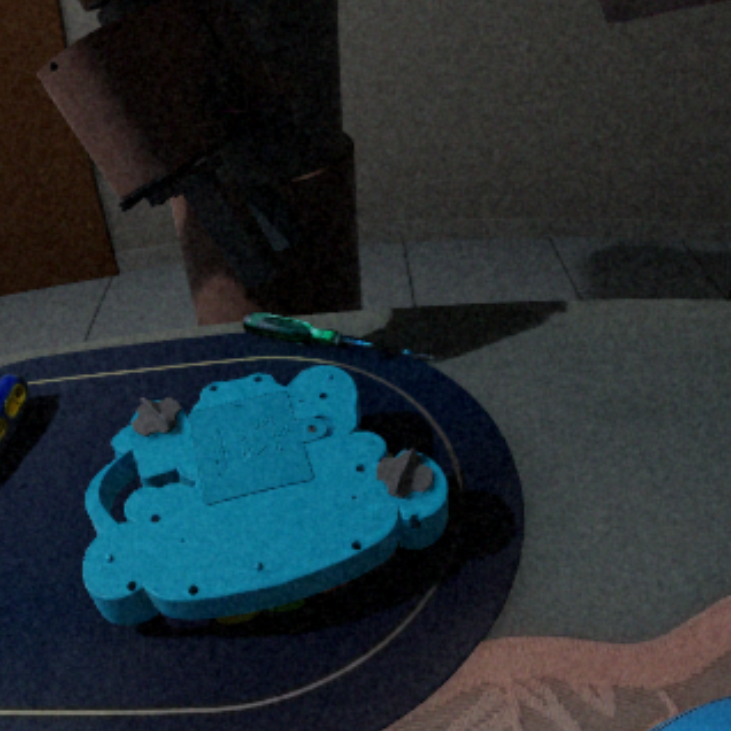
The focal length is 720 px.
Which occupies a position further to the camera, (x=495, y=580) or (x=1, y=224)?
(x=1, y=224)

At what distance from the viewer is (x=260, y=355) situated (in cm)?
46.7

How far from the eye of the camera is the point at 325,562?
0.962ft

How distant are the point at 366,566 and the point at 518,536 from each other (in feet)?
0.27

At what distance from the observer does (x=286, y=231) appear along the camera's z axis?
44.6 centimetres

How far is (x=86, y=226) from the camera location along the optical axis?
205.3 centimetres

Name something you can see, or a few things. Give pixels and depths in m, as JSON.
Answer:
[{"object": "green screwdriver", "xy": [295, 329], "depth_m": 0.463}, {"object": "blue toy elephant piano", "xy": [304, 520], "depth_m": 0.309}]

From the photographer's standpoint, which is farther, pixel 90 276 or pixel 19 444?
pixel 90 276

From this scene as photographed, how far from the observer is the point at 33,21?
65.48 inches

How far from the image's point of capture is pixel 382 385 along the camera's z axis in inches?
17.12

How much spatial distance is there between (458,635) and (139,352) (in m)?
0.30

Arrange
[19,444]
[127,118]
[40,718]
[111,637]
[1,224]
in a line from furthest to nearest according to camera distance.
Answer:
[1,224] > [19,444] > [127,118] > [111,637] > [40,718]

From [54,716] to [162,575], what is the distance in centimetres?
8.4

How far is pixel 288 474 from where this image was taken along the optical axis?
1.074 ft

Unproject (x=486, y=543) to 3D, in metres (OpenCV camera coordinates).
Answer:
(0.058, 0.085, 0.336)

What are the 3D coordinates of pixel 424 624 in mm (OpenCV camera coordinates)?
(25, 113, 302)

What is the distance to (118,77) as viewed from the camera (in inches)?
12.56
